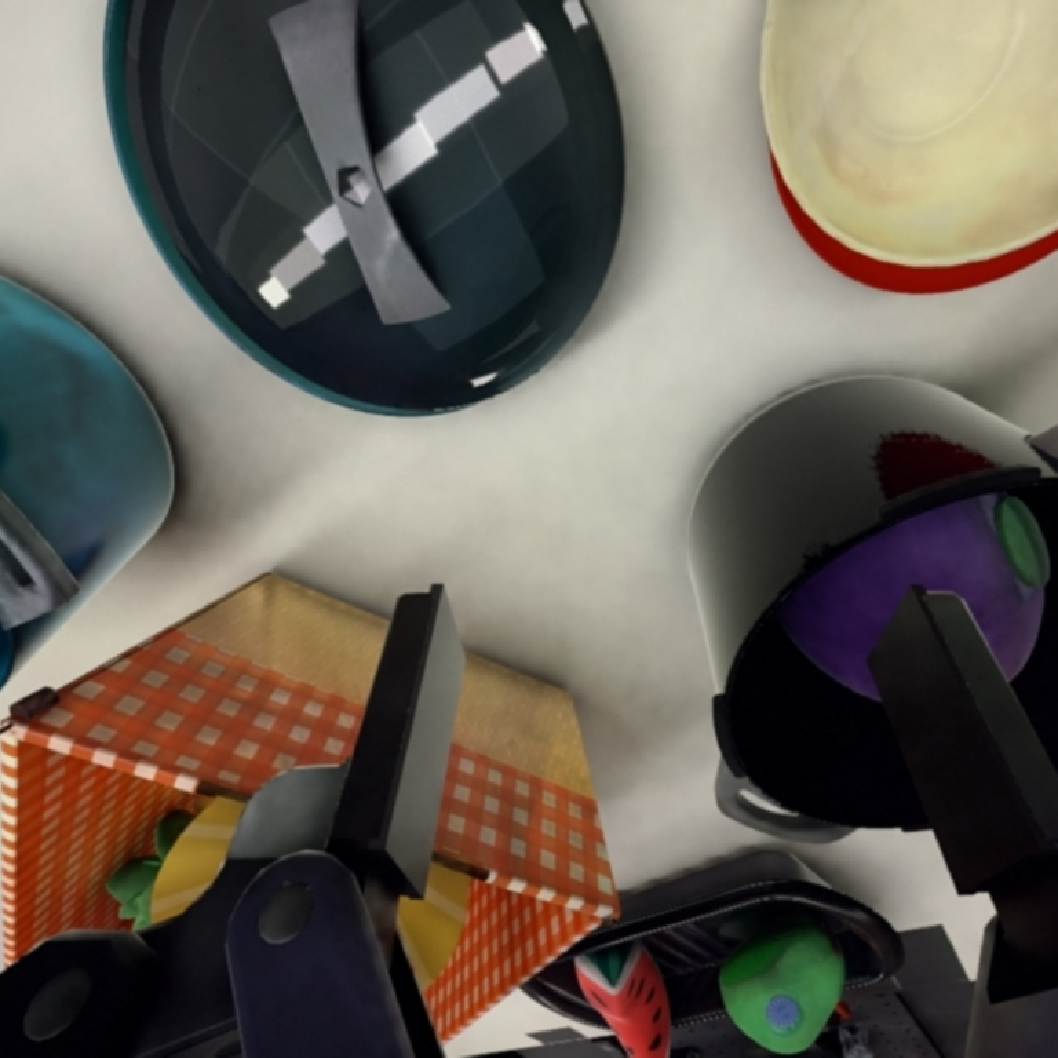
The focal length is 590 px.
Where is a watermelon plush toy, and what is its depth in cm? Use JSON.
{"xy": [627, 980], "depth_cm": 36.1}
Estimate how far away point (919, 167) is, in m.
0.14
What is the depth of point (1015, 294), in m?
0.17
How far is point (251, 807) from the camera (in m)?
0.07
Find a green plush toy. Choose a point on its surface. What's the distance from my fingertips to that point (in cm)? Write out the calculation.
Where the fingertips would meet: pixel (669, 587), depth ~ 10.4 cm
Green plush toy: pixel (773, 974), depth ~ 35.4 cm
Forward = object depth - fingertip depth = 35.4 - 10.4 = 25.0 cm
Right of the fingertips ~ 9.5 cm
Down from the fingertips ~ 25.9 cm
Distance = sqrt(forward**2 + right**2 + down**2) = sqrt(25.0**2 + 9.5**2 + 25.9**2) = 37.2 cm
